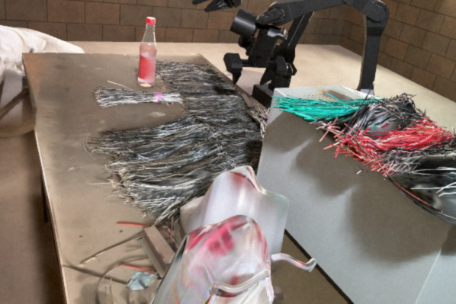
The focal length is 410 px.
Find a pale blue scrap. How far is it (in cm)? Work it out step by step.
Location: (142, 282)
Endpoints: (128, 281), (153, 281)
Apparent size = 153 − 128 = 25 px
True size ≈ 3.6 cm
Distance = focal length × true size / apparent size = 410 × 3.6 / 25 = 59.0 cm
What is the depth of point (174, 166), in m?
0.861
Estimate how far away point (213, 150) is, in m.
0.928
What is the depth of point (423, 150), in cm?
55.9
